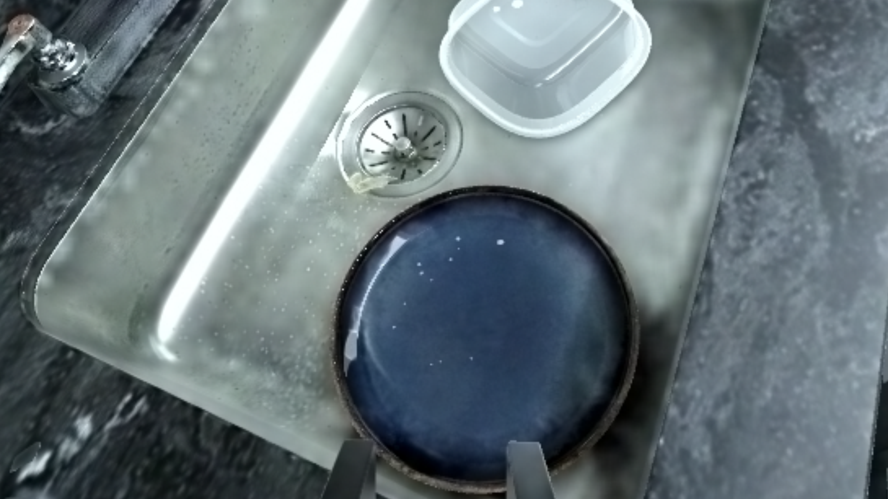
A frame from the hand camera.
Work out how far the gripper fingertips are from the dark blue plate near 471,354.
33.0 cm
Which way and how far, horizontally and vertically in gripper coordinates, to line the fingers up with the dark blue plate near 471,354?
1.6 cm right, then 6.3 cm down
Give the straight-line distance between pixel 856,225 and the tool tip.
29.0 cm
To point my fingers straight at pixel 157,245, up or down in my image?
up
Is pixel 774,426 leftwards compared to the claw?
no
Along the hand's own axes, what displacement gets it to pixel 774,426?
15.1 cm right, then 4.8 cm down, then 15.6 cm forward
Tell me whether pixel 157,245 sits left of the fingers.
yes
